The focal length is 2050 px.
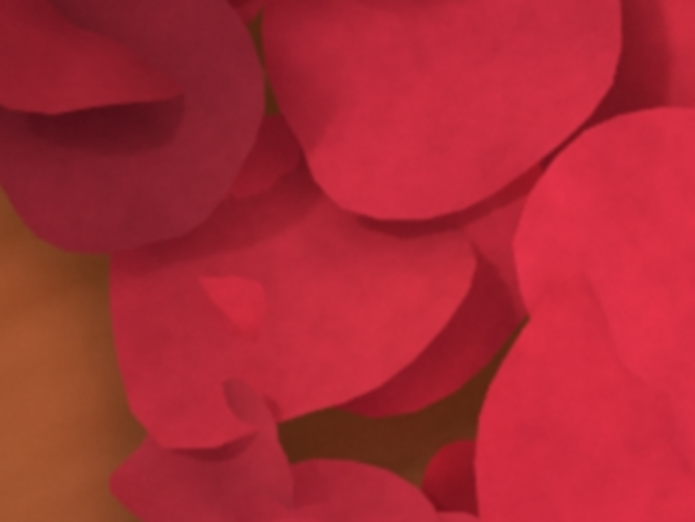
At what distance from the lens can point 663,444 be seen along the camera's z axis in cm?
21.6

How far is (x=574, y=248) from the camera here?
0.720 ft

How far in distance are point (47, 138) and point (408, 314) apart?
0.044 meters

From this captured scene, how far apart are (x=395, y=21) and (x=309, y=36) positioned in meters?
0.010

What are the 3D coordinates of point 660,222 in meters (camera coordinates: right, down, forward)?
(0.034, -0.004, 0.222)

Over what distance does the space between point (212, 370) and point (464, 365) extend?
0.028 meters

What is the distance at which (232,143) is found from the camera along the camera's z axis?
225mm

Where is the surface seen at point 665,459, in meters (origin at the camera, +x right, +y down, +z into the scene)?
(0.034, 0.021, 0.215)

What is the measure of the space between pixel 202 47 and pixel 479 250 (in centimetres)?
3.8

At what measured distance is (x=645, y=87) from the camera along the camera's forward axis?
0.233 meters

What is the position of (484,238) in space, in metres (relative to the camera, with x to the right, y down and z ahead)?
(0.015, -0.003, 0.229)

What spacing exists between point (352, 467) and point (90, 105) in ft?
0.156

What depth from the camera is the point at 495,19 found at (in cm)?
23.0

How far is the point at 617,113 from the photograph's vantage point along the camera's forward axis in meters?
0.233

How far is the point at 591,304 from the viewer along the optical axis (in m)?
0.219

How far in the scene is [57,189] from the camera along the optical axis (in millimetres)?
223

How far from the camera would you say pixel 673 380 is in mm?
218
